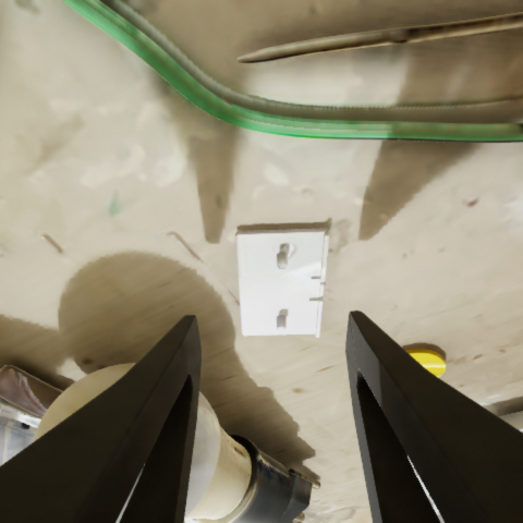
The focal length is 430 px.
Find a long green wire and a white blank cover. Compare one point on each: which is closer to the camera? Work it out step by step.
Long green wire: pixel (137, 46), depth ~ 8.7 cm
White blank cover: pixel (281, 286), depth ~ 12.9 cm
Compare the depths: 8.7 < 12.9
Closer to the camera: long green wire
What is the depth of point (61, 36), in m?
0.089
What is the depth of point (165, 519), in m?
0.086
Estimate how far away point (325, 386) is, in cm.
16.4
